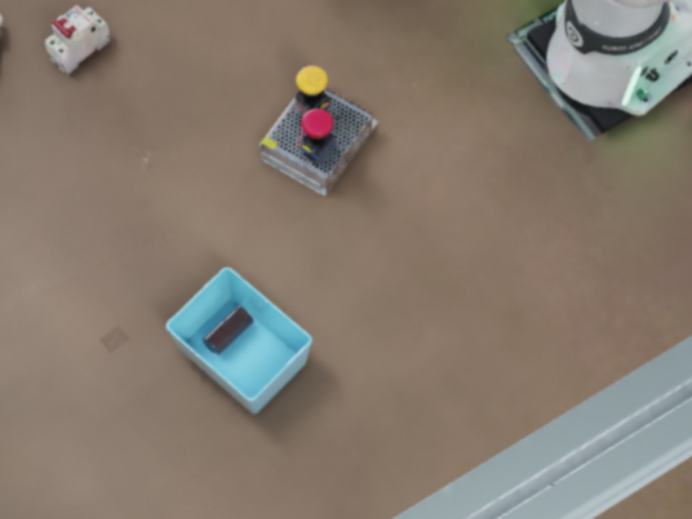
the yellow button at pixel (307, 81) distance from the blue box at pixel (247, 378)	1.2 feet
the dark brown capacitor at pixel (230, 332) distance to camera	6.6 feet
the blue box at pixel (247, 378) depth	6.6 feet
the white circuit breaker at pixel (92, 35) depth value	7.1 feet
